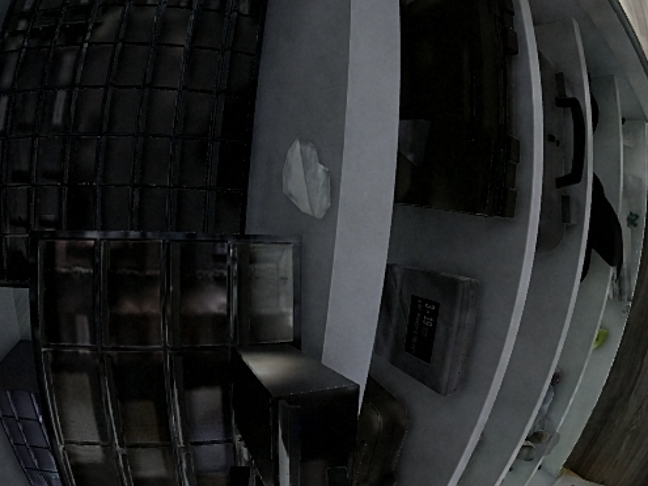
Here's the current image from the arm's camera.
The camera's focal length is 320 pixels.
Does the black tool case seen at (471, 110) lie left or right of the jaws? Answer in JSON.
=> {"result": "right"}
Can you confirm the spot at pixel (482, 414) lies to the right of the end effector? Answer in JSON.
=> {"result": true}
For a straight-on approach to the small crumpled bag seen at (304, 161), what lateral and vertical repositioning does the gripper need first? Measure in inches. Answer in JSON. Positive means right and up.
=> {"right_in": 0.4, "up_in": 5.1}
